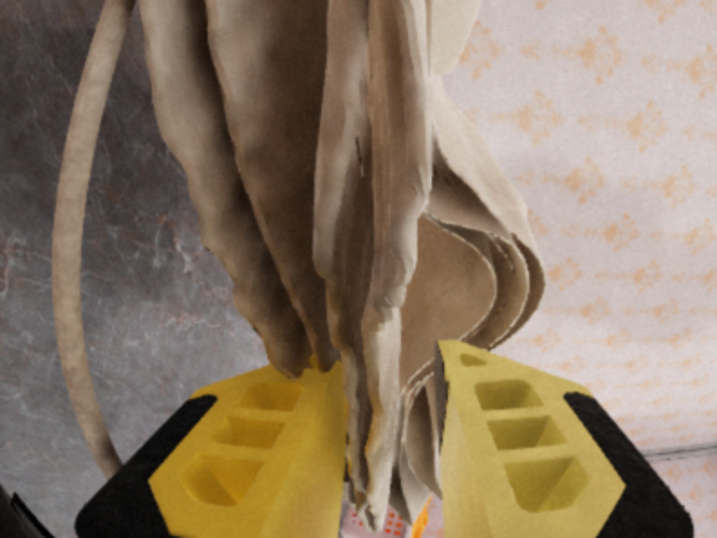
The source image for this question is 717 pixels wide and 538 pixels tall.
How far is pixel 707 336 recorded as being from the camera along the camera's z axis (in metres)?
0.500

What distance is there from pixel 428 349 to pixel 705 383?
0.847 m

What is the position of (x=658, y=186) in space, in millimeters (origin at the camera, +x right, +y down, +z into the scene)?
(344, -94, 369)

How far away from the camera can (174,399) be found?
198mm

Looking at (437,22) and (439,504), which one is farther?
(439,504)

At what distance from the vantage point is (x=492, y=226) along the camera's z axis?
98 millimetres

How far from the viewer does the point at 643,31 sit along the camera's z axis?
0.267m

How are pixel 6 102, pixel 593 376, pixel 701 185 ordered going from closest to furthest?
1. pixel 6 102
2. pixel 701 185
3. pixel 593 376

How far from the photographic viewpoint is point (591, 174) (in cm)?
38.5

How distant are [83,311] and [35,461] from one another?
0.066m

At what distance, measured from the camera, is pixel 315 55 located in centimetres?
6.7

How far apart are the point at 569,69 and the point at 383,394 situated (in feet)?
1.258

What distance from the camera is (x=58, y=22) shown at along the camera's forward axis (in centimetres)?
10.8

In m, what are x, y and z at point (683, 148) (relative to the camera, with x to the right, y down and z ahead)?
(0.356, -0.132, 0.329)

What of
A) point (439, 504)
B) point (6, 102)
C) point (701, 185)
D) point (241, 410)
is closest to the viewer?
point (241, 410)

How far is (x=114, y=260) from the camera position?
15.9cm

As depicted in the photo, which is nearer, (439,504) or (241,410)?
(241,410)

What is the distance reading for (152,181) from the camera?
0.592ft

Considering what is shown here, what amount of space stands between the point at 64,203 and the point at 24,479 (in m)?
0.137

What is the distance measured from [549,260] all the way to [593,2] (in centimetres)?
31.5

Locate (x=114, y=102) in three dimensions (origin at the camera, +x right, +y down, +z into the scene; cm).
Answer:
(-11.0, -7.5, 14.9)

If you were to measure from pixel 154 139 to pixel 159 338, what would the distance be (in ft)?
0.331
